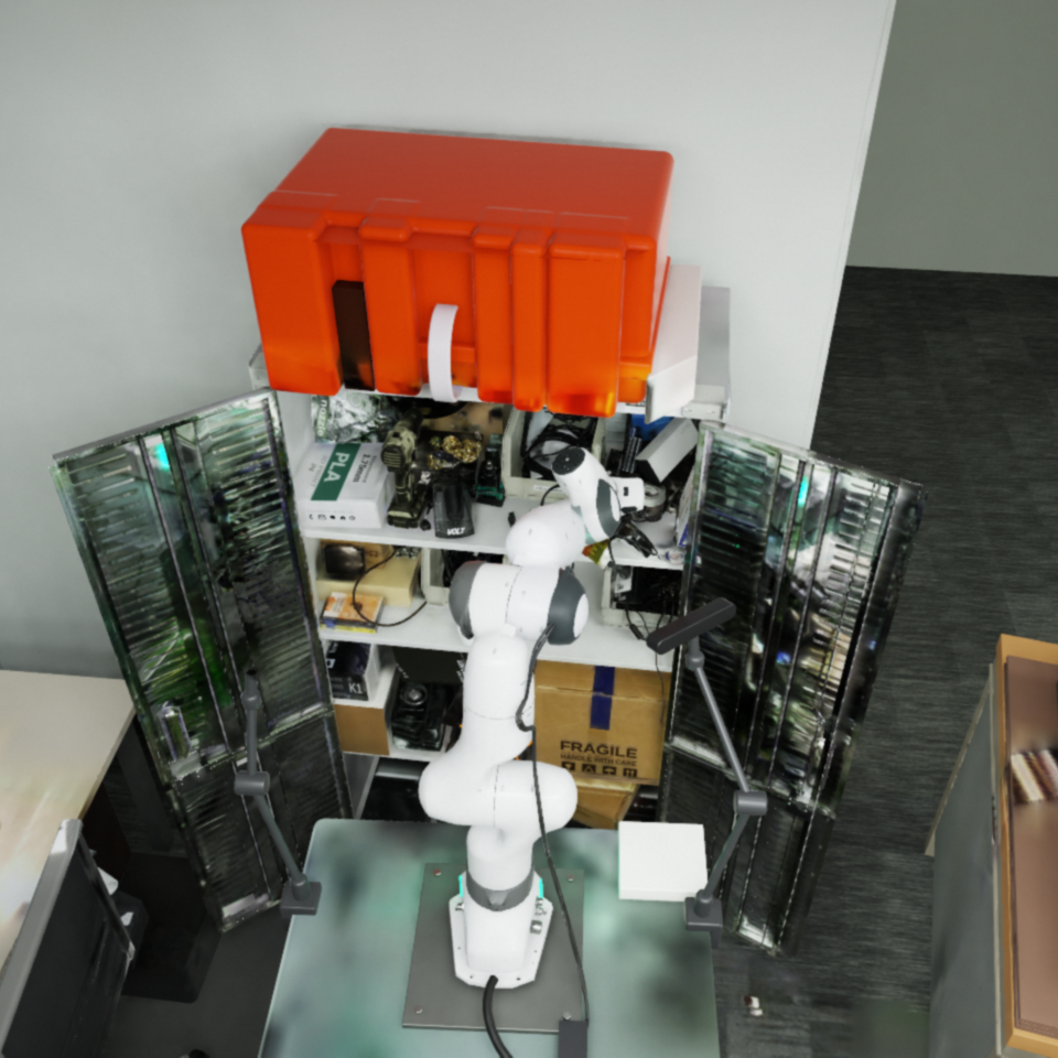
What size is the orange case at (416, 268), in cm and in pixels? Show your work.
Actual span ≈ 71.3 cm
Endpoints: (245, 256), (666, 286)
Apparent span = √((666 - 245)² + (286 - 256)²) = 422 px
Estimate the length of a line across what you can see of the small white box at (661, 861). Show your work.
Actual span ≈ 16.5 cm
Endpoints: (618, 861), (706, 861)
Apparent span = 706 - 618 = 88 px
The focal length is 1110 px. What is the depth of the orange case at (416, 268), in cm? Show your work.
Depth = focal length · actual span / apparent span = 1110 · 71.3 / 422 = 187.5 cm
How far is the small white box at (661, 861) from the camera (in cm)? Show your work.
Depth = focal length · actual span / apparent span = 1110 · 16.5 / 88 = 208.1 cm
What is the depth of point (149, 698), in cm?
240.7
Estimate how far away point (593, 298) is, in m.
1.844
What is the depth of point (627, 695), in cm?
263.9
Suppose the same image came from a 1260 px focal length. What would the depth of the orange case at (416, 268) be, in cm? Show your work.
Depth = focal length · actual span / apparent span = 1260 · 71.3 / 422 = 212.9 cm
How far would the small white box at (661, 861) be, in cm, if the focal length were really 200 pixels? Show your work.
Depth = focal length · actual span / apparent span = 200 · 16.5 / 88 = 37.5 cm
